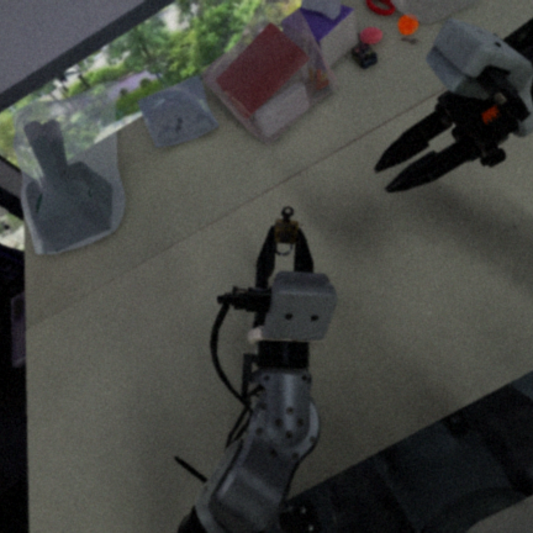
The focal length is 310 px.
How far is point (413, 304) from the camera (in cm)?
39.2
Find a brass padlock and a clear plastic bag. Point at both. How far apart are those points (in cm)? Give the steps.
Brass padlock: pixel (284, 226), depth ≈ 32.2 cm
Clear plastic bag: pixel (278, 56), depth ≈ 53.6 cm
Difference in the image plane ≈ 32.0 cm
Depth difference = 53.6 − 32.2 = 21.4 cm
Distance = √(difference in the image plane² + depth difference²) = √(32.0² + 21.4²) = 38.5 cm
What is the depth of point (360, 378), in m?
0.373
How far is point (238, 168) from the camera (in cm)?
57.6
